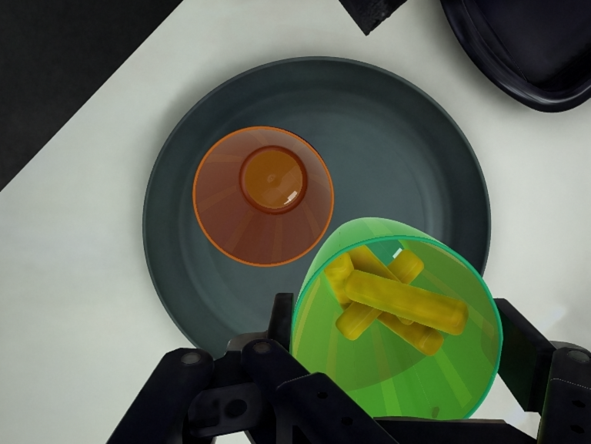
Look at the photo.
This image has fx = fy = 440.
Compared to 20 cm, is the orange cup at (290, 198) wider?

No

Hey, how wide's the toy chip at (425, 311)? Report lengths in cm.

1.3

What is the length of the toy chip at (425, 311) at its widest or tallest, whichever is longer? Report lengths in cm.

5.0

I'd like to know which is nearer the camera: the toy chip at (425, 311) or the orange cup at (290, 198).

toy chip

